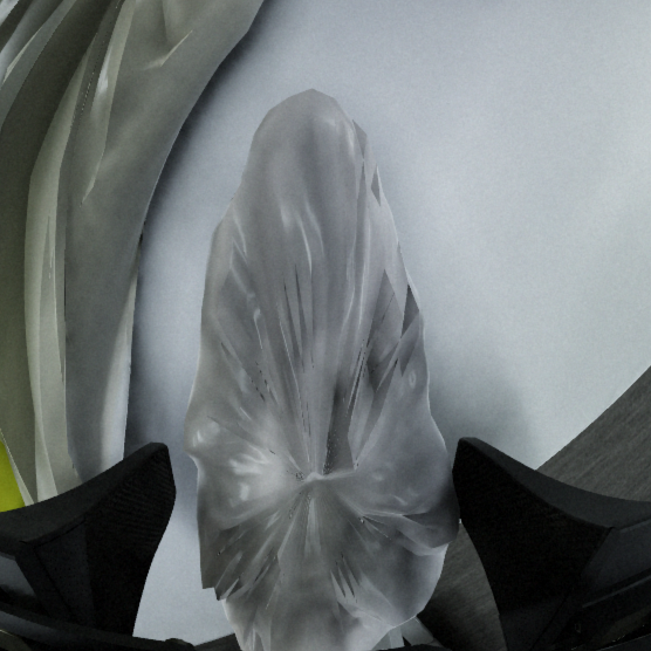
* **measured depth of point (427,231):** 133 mm.
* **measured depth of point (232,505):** 87 mm.
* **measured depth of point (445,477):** 99 mm.
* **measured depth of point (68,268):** 87 mm.
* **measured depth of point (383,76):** 126 mm.
